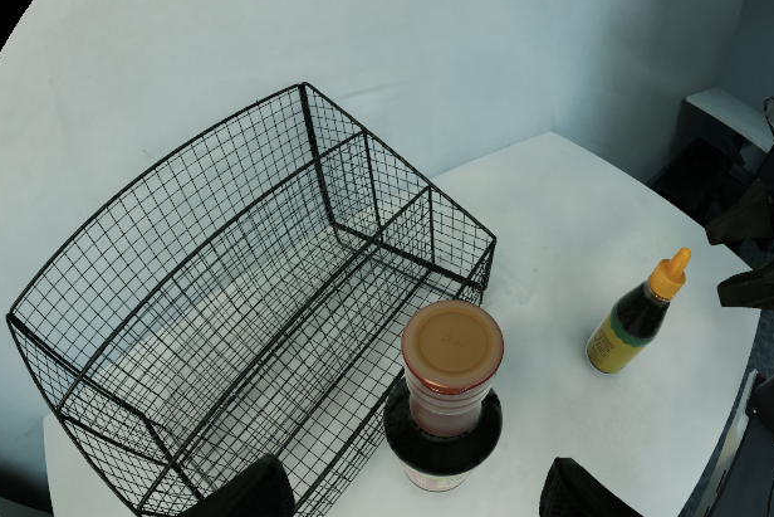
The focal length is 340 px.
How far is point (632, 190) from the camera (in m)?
0.575
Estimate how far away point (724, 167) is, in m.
1.043
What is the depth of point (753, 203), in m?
0.184
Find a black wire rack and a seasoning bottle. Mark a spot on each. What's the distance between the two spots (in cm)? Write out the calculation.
Black wire rack: at (310, 131), depth ≈ 33.4 cm
Seasoning bottle: at (436, 424), depth ≈ 12.6 cm
Offset in the image plane ≈ 26.5 cm
Depth offset = 33.4 - 12.6 = 20.8 cm
Straight-line distance = √(offset in the image plane² + depth offset²) = √(26.5² + 20.8²) = 33.7 cm
